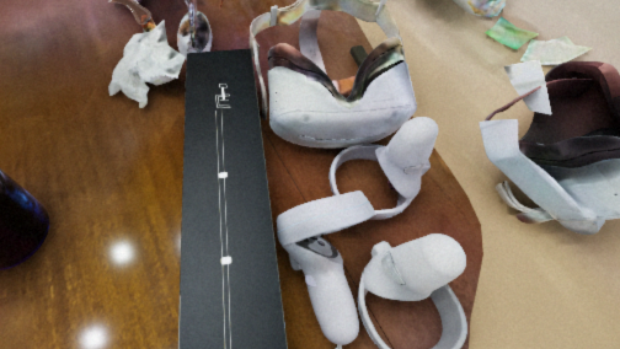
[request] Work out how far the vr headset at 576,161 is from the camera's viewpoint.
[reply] 14.4 inches.
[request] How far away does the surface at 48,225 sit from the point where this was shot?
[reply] 13.5 inches.
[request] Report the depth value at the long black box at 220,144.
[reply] 14.0 inches.
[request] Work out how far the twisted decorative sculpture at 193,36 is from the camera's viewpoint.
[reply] 18.2 inches.
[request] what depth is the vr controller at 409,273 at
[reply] 12.0 inches.
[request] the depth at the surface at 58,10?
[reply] 20.2 inches.
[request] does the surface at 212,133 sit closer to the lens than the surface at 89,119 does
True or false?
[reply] True.
